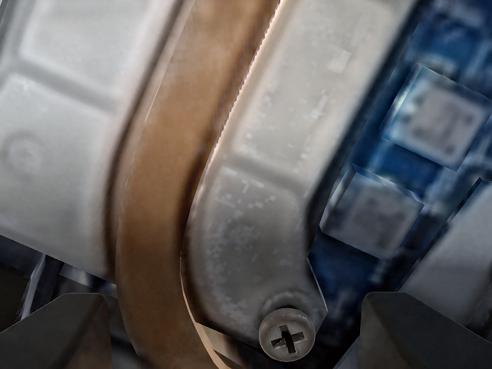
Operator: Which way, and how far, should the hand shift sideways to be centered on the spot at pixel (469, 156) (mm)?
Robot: Right: 28 mm
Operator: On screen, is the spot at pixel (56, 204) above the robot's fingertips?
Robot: Yes
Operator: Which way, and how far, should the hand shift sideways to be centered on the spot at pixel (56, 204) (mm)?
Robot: Left: 20 mm
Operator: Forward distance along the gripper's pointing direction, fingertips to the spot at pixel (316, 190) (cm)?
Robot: 0.9 cm
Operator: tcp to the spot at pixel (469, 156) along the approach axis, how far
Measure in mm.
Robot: 17 mm
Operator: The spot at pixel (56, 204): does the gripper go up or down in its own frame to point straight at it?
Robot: Up
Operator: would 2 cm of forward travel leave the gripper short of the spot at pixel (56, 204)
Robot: No
